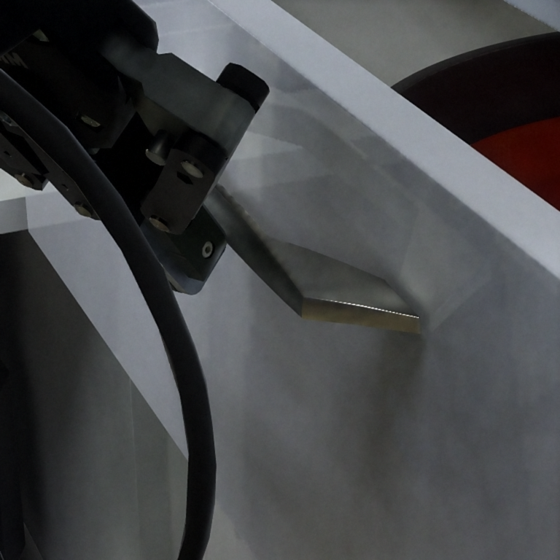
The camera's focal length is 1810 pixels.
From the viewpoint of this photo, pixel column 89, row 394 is 1.055 m away.
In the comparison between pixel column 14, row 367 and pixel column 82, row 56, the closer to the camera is pixel column 82, row 56.
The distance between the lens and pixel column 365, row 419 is 0.507 m.
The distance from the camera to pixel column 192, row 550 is 0.354 m.
